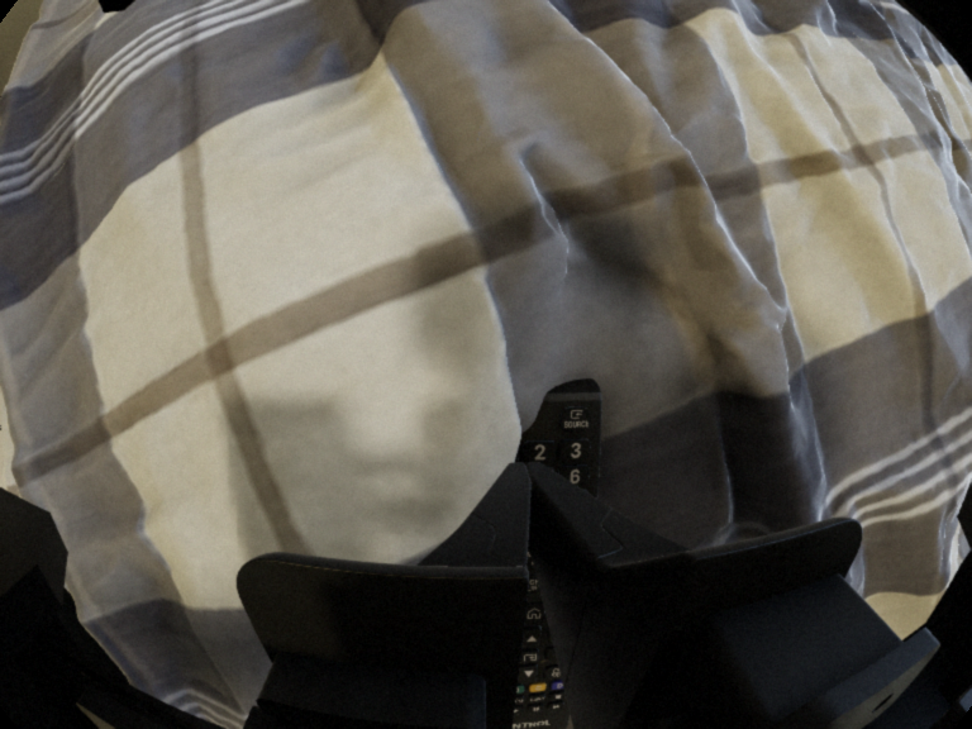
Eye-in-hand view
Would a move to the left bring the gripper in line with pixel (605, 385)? no
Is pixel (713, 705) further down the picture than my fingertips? yes
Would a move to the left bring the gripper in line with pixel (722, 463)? no
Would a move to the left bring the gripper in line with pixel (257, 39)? yes
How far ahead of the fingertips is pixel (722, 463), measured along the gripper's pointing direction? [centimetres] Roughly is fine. 2 cm
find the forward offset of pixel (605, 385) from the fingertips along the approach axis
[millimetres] 34 mm
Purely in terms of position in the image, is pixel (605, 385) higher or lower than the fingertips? higher
